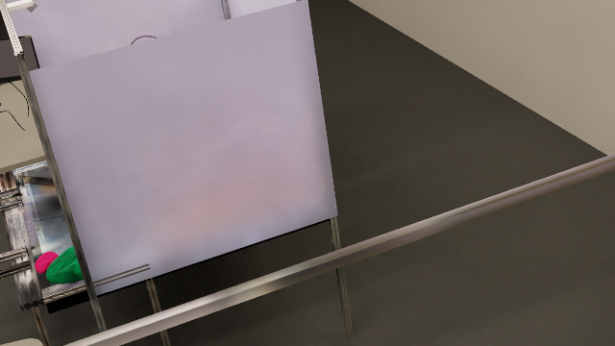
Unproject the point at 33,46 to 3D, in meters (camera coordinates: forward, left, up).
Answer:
(4.287, 1.300, 0.599)

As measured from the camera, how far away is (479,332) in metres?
4.202

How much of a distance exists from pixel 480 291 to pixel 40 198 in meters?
2.181

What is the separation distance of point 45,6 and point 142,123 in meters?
1.265

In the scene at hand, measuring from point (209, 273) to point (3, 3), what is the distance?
74.09 inches

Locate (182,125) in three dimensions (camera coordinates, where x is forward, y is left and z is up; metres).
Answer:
(3.504, 0.486, 0.184)

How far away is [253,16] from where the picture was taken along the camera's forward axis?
3428 millimetres

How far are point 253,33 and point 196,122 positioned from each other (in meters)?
0.411

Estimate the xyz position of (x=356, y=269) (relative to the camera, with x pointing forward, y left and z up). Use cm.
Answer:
(476.9, -26.1, -50.9)

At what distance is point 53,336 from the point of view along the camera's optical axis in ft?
15.168

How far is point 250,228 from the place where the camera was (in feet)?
12.521

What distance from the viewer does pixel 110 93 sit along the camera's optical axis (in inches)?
131.59

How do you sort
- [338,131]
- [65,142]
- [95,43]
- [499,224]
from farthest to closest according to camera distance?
[338,131], [499,224], [95,43], [65,142]

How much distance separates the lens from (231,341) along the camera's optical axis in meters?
4.391

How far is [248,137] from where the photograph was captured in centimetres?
363.5

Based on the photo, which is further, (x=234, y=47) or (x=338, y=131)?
(x=338, y=131)

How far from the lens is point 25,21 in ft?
14.246

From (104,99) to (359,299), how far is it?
181.3 cm

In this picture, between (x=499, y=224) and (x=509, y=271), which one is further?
(x=499, y=224)

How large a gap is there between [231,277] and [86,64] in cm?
190.4

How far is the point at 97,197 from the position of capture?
11.470 ft

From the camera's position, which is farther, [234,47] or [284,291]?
[284,291]

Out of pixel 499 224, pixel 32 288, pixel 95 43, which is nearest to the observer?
pixel 32 288
